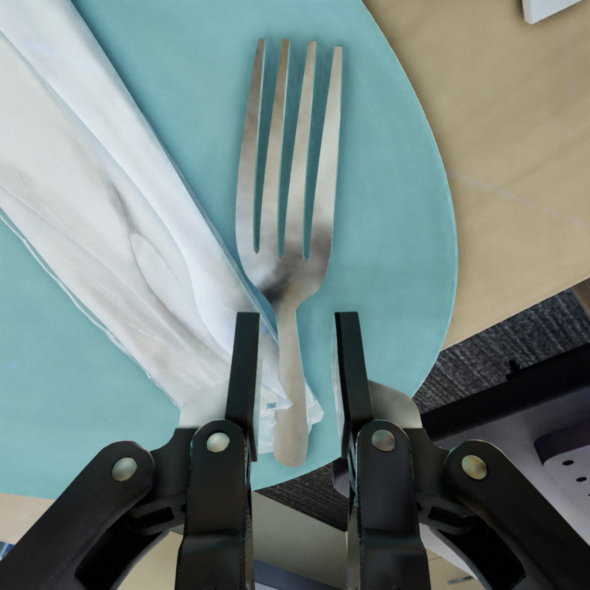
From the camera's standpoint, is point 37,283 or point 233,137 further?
point 37,283

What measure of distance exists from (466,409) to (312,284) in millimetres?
173

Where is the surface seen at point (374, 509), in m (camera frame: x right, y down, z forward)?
(0.015, 0.042, 0.088)

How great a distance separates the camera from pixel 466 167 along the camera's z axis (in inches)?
5.03

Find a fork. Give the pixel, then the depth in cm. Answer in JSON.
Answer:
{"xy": [279, 279], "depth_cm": 11.6}

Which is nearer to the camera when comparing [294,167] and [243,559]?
[243,559]

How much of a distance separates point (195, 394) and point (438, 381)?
57.06 inches

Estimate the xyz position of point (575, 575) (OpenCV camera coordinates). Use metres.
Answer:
(0.049, 0.049, 0.079)

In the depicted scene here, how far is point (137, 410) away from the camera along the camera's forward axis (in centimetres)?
20.1

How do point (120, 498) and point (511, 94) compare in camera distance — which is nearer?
point (120, 498)

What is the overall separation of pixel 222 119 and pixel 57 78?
3.6 cm

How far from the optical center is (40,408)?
0.199m

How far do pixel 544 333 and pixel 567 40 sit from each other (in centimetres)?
137.4

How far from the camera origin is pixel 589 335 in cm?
130.9

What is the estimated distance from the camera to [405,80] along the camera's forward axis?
0.308ft

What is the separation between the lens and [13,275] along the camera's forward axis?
0.148 meters

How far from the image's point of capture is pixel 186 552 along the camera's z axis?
79 millimetres

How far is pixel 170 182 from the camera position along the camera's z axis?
11.5cm
